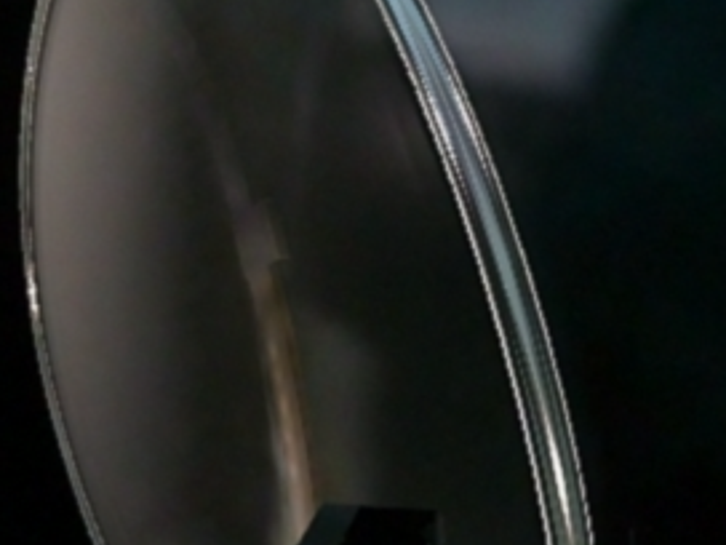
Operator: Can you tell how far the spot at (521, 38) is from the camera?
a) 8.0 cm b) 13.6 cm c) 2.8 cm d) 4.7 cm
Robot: a
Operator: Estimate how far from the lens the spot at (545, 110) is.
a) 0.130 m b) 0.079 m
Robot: b
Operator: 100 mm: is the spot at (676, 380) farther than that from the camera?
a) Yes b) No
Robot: b
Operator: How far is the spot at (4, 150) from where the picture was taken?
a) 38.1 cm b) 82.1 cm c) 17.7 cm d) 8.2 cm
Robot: a
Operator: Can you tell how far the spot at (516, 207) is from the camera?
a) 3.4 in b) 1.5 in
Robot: a
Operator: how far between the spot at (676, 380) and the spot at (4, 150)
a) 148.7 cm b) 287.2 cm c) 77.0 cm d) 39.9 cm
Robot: d
